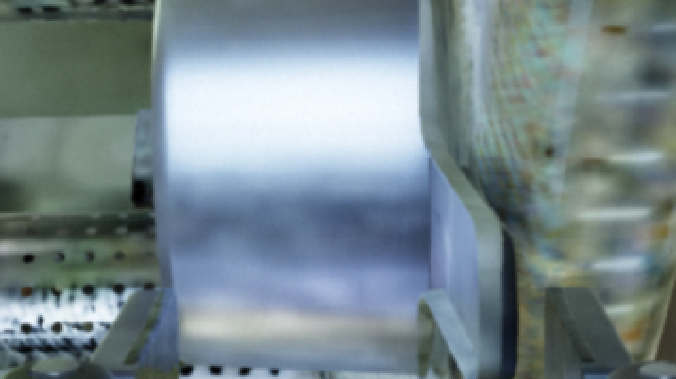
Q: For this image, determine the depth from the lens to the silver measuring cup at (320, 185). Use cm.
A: 23.6 centimeters
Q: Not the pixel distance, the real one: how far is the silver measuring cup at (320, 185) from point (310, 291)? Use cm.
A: 1.9 centimeters
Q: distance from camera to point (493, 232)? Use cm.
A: 17.5 centimeters
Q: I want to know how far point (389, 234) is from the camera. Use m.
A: 0.237 meters
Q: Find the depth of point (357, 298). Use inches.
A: 9.6 inches
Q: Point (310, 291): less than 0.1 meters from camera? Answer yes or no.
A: no
